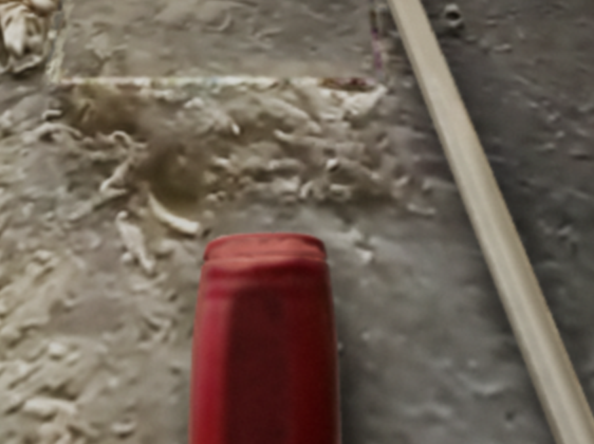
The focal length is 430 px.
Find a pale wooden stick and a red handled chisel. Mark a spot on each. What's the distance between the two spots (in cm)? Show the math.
Pale wooden stick: at (517, 274), depth: about 12.3 cm
Red handled chisel: at (259, 344), depth: about 10.0 cm
Gap in the image plane: about 7.3 cm
Depth gap = 12.3 - 10.0 = 2.3 cm
Straight-line distance = sqrt(gap in the image plane^2 + depth gap^2) = sqrt(7.3^2 + 2.3^2) = 7.7 cm
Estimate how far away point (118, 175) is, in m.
0.142
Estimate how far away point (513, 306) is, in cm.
12.1
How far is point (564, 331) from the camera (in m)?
0.125
